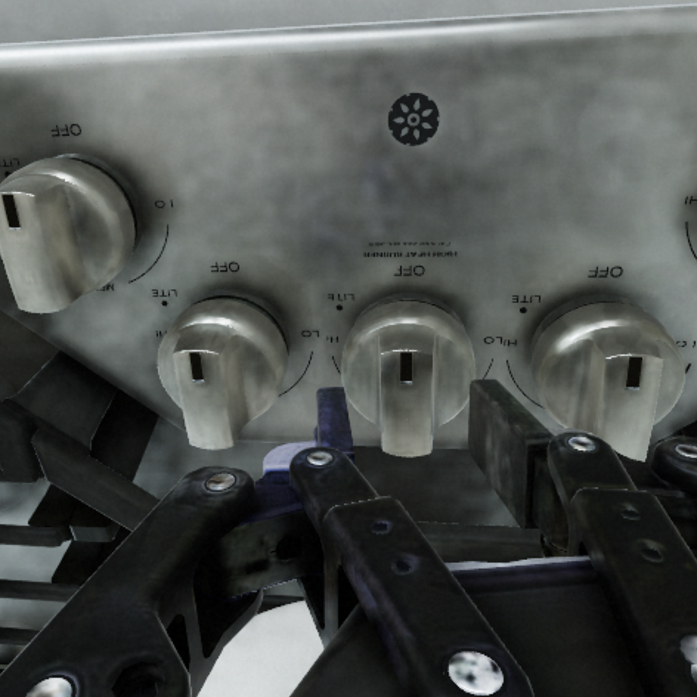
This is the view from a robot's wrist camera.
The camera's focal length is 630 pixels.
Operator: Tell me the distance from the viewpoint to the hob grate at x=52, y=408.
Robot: 23.0 cm.
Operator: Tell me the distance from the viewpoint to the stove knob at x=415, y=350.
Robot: 17.8 cm.
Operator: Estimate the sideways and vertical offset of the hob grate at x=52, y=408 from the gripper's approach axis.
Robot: Left by 11.7 cm; down by 2.4 cm.
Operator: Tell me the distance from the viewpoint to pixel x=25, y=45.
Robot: 19.7 cm.
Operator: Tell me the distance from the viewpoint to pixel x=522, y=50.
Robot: 17.7 cm.
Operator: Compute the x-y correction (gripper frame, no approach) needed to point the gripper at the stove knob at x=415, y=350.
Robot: Right by 0.5 cm; up by 1.3 cm.
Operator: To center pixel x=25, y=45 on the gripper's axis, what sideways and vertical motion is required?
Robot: Left by 11.2 cm; up by 10.0 cm.
